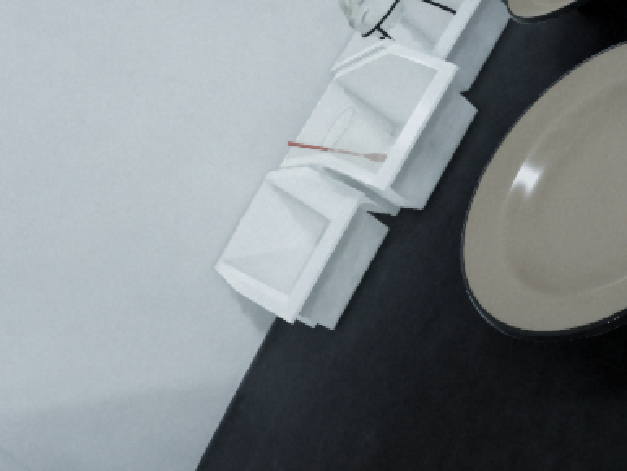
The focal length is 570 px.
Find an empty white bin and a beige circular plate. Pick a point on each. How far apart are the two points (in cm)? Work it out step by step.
Empty white bin: at (320, 270), depth ~ 59.5 cm
Beige circular plate: at (572, 215), depth ~ 35.5 cm
Offset across the image ~ 18.5 cm
Depth offset = 59.5 - 35.5 = 24.0 cm
Straight-line distance = sqrt(offset across the image**2 + depth offset**2) = sqrt(18.5**2 + 24.0**2) = 30.3 cm
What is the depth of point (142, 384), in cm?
77.6
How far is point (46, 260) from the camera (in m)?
0.687
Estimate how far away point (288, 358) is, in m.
0.722
